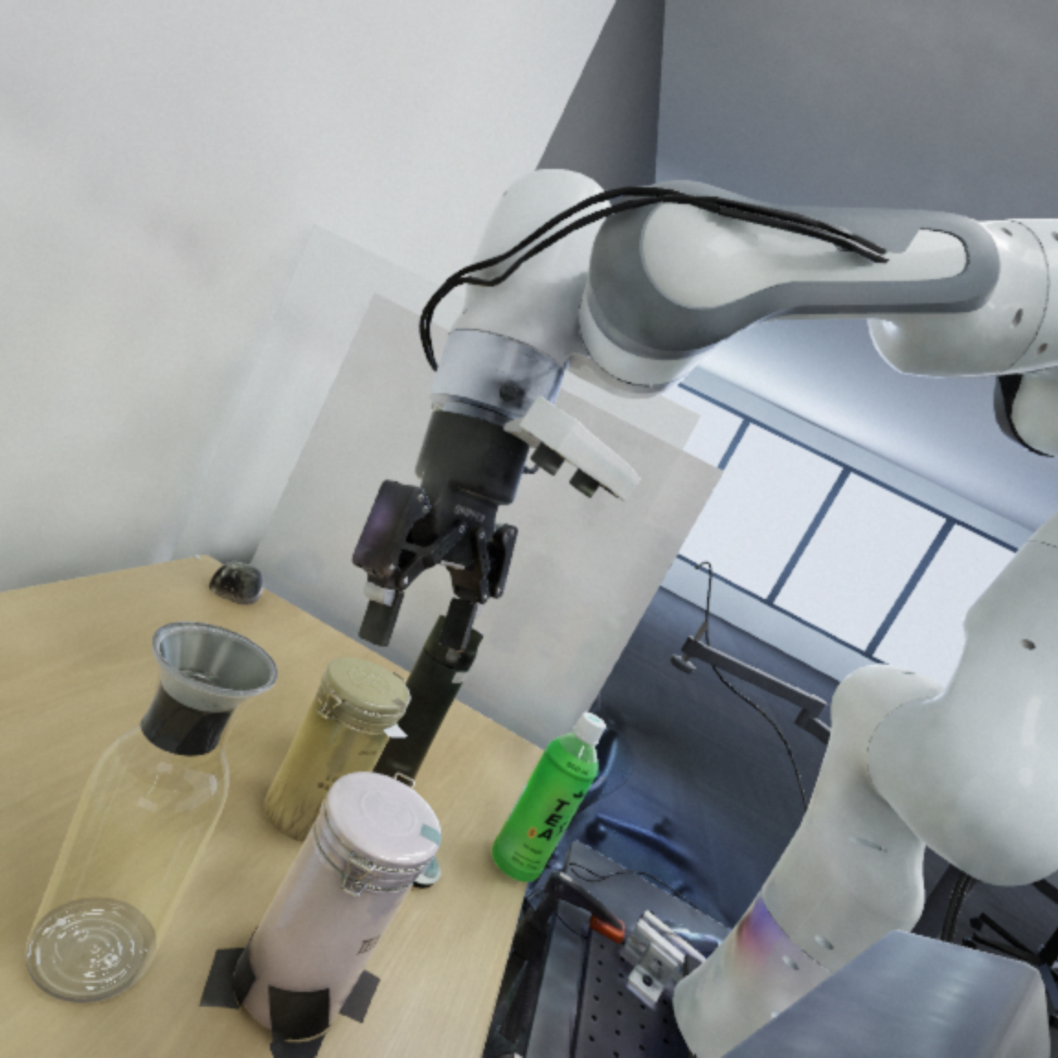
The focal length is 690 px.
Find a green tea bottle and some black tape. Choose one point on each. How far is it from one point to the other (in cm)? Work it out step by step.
Green tea bottle: pixel (546, 803), depth ≈ 78.1 cm
Black tape: pixel (215, 978), depth ≈ 52.2 cm
Difference across the image ≈ 26.5 cm
Depth difference = 78.1 − 52.2 = 25.9 cm
Distance = √(difference across the image² + depth difference²) = √(26.5² + 25.9²) = 37.1 cm
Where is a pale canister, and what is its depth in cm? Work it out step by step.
Location: (371, 838)
Opposite edges: (283, 879), (383, 933)
Span in the image = √((383 − 283)² + (933 − 879)²) = 114 px
Real span ≈ 8.5 cm
Distance = focal length × real span / span in the image = 690 × 8.5 / 114 = 51.4 cm
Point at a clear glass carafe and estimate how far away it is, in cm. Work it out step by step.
Location: (142, 823)
Opposite edges: (77, 806), (201, 857)
Span in the image = √((201 − 77)² + (857 − 806)²) = 134 px
Real span ≈ 8.6 cm
Distance = focal length × real span / span in the image = 690 × 8.6 / 134 = 44.3 cm
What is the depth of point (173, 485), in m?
1.236
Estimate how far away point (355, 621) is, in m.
1.230
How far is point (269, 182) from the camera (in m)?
1.077
